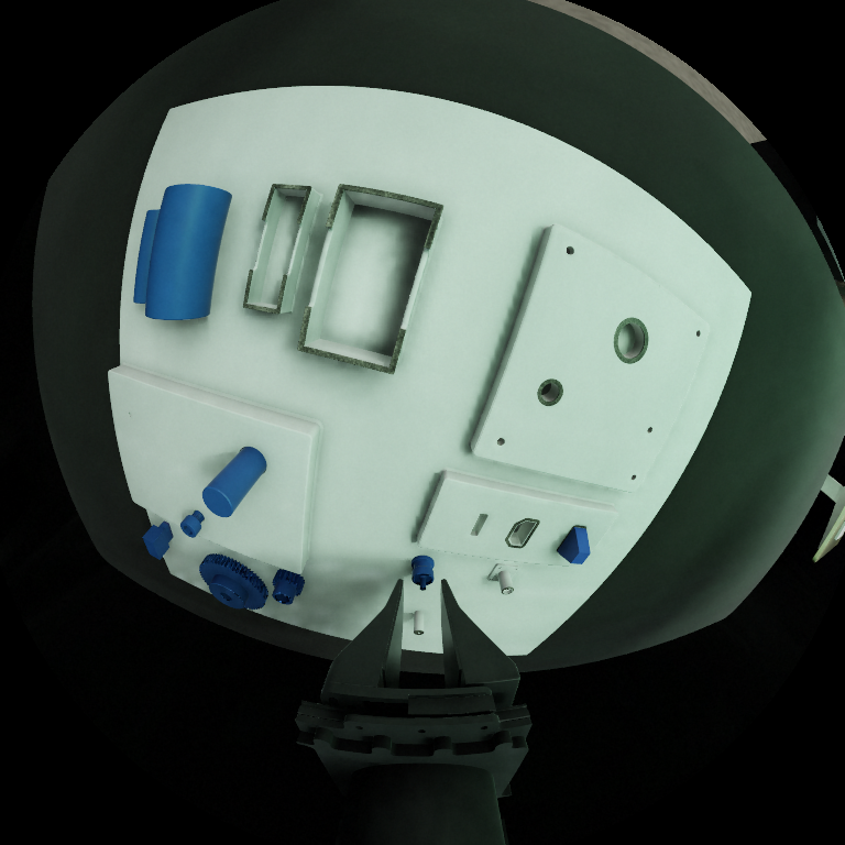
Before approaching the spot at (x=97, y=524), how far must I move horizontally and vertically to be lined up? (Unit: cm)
left 39.2, down 3.2
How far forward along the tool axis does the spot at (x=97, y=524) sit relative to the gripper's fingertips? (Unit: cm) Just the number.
4.5
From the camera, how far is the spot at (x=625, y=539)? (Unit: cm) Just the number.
18.0
